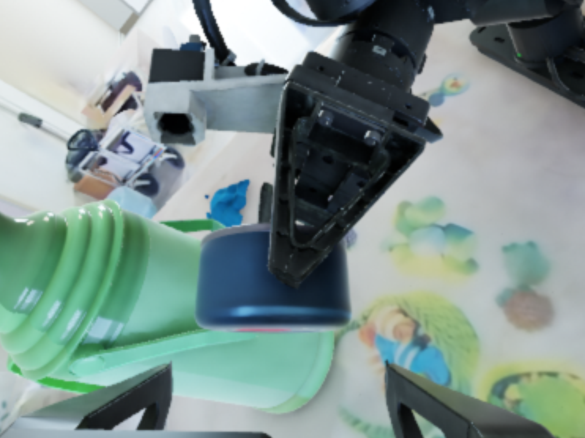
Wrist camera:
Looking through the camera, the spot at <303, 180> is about 0.24 meters away.
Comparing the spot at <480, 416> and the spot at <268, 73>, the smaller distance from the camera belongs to the spot at <480, 416>.
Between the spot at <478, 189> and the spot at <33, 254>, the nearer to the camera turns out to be the spot at <33, 254>.
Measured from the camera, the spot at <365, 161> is 0.16 meters away.
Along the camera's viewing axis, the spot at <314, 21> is 0.22 meters out.
